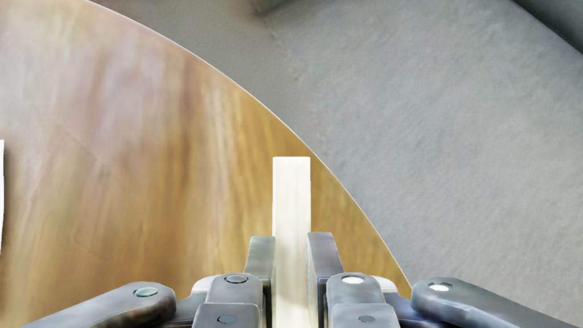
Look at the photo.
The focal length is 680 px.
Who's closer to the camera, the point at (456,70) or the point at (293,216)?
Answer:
point at (293,216)
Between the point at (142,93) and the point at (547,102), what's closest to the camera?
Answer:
point at (142,93)
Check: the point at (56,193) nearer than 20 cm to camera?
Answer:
no
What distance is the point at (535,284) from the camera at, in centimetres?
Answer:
111.9
